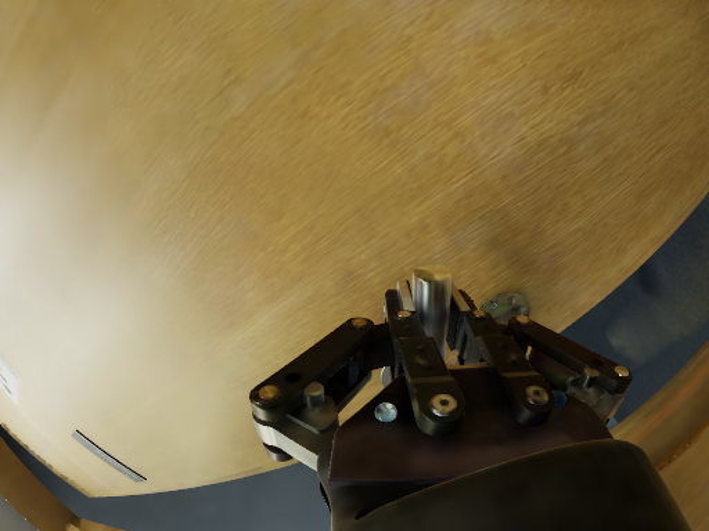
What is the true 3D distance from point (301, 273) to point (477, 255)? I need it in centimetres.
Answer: About 11.2 centimeters
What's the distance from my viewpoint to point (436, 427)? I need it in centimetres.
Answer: About 6.0 centimeters
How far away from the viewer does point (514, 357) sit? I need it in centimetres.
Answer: About 8.3 centimeters
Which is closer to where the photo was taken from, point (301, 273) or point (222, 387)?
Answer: Point (301, 273)
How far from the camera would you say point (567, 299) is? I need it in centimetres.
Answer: About 20.5 centimeters
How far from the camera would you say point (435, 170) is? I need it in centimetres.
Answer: About 16.1 centimeters
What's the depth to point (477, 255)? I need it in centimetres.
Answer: About 18.5 centimeters
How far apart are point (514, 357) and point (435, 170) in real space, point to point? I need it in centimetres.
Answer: About 11.3 centimeters
